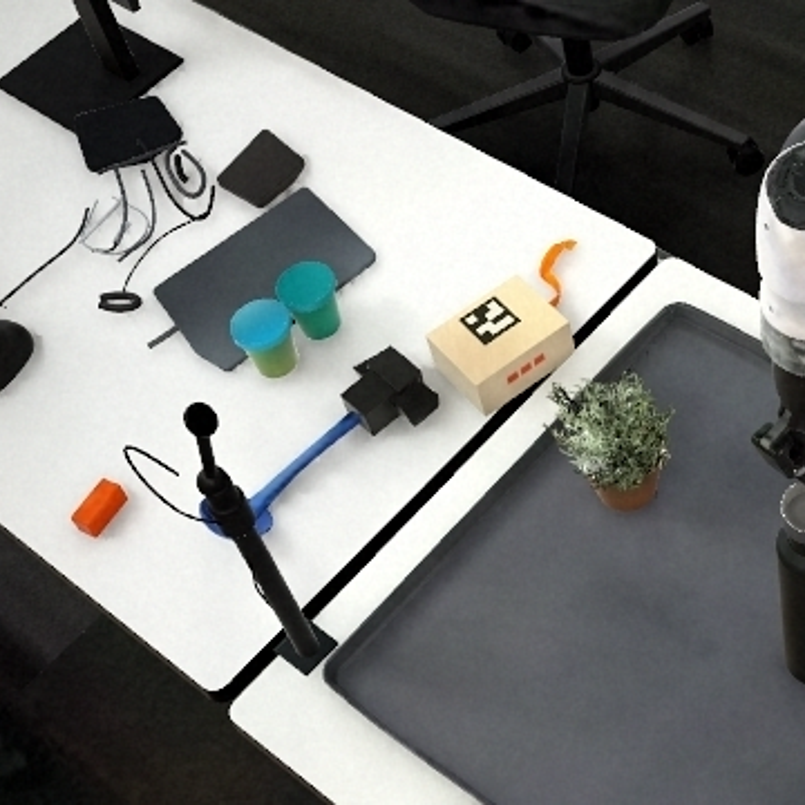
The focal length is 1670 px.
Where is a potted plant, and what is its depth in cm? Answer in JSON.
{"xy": [609, 446], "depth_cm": 172.1}
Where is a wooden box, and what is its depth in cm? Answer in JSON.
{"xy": [515, 341], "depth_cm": 192.2}
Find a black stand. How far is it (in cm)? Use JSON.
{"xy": [101, 97], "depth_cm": 235.2}
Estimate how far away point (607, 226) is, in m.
2.095
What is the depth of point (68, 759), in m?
2.583
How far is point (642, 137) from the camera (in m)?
3.249
